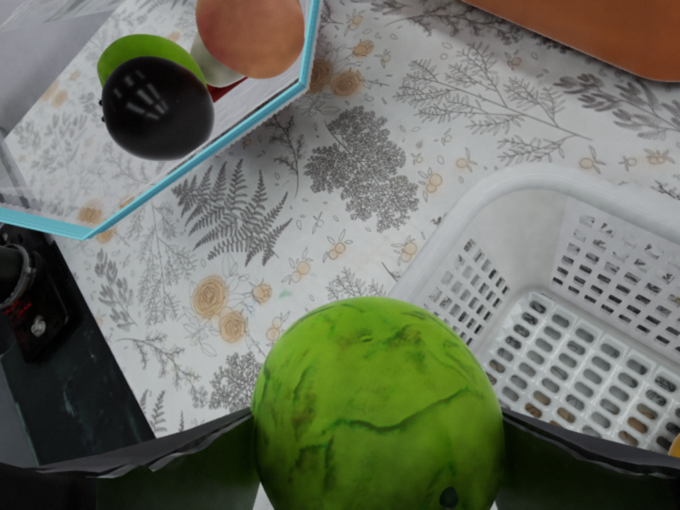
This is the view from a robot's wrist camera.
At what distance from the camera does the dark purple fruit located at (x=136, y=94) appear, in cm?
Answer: 25.0
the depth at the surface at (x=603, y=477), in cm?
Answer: 6.1
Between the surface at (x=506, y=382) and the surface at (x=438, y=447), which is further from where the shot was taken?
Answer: surface at (x=506, y=382)
